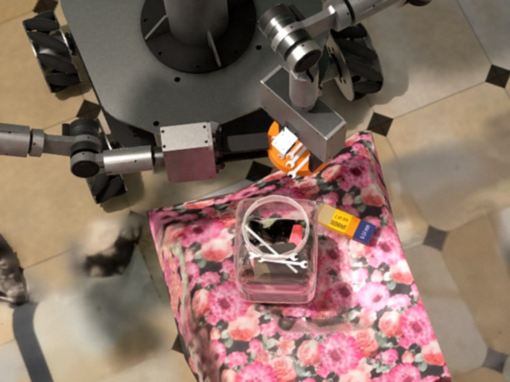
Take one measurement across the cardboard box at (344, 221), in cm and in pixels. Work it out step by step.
True span: about 4.0 cm
Edges: (339, 234), (348, 214)
Apparent span = sqrt((348 - 339)^2 + (234 - 214)^2) = 22 px
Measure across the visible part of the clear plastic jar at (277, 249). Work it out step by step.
True span: about 13.7 cm
Edges: (234, 247), (317, 251)
Apparent span = sqrt((317 - 234)^2 + (251 - 247)^2) = 83 px
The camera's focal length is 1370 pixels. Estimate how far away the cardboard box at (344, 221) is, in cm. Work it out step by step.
Distance = focal length * true span / apparent span = 1370 * 4.0 / 22 = 249.1 cm
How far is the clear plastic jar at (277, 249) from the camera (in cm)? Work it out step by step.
Distance = focal length * true span / apparent span = 1370 * 13.7 / 83 = 226.1 cm
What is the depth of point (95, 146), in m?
2.28
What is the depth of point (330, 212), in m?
2.44
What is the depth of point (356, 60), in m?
3.09
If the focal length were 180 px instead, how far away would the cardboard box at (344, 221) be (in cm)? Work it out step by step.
Distance = focal length * true span / apparent span = 180 * 4.0 / 22 = 32.7 cm
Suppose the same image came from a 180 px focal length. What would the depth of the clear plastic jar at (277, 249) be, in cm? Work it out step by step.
Distance = focal length * true span / apparent span = 180 * 13.7 / 83 = 29.7 cm
